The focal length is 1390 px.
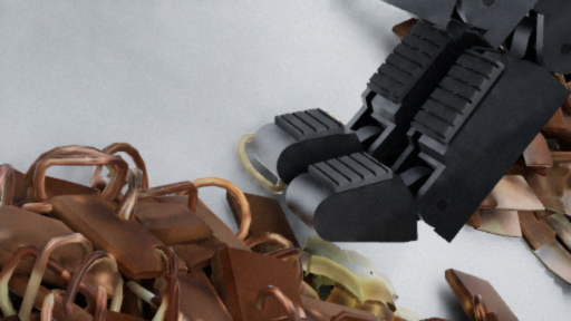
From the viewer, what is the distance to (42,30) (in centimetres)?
37.6

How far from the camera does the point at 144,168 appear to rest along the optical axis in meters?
0.344

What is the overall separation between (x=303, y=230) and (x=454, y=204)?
0.051 meters

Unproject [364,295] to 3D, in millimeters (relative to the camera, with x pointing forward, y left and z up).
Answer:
(364, -21, -36)

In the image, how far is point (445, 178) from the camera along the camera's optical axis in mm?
359

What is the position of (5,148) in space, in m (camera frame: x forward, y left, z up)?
(0.335, 0.068, 0.003)

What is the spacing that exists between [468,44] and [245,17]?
0.093 m

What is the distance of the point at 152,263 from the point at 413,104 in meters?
0.113

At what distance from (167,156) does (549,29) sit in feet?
0.349

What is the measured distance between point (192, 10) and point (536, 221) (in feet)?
0.463

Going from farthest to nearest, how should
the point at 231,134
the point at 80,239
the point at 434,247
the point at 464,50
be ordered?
the point at 434,247 → the point at 231,134 → the point at 464,50 → the point at 80,239

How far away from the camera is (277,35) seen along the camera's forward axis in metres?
0.458

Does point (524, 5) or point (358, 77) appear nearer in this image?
point (524, 5)

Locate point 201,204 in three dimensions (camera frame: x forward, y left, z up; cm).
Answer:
(35.9, 2.2, -1.1)

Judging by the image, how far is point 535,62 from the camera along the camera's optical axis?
0.368 metres

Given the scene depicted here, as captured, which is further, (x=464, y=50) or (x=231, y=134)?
(x=231, y=134)

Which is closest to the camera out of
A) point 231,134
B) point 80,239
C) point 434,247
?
point 80,239

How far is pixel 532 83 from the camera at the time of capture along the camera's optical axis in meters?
0.360

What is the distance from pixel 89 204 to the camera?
313mm

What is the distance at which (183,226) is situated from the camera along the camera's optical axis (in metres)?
0.324

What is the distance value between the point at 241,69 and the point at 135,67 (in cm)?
4.6

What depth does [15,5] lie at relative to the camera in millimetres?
376
